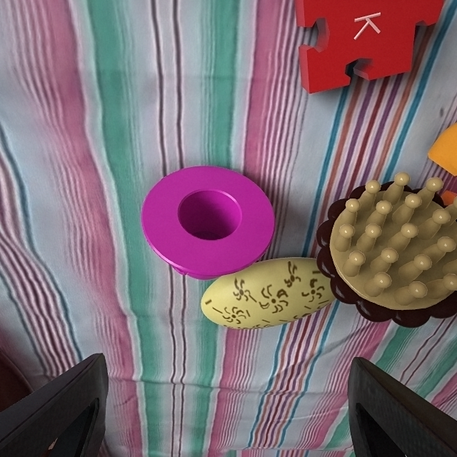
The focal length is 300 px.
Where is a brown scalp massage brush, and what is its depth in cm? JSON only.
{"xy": [378, 228], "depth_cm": 11.6}
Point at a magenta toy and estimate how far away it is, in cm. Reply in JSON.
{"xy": [184, 208], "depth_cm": 13.7}
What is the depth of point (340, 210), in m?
0.145
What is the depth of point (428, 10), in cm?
9.8
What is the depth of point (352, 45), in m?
0.104
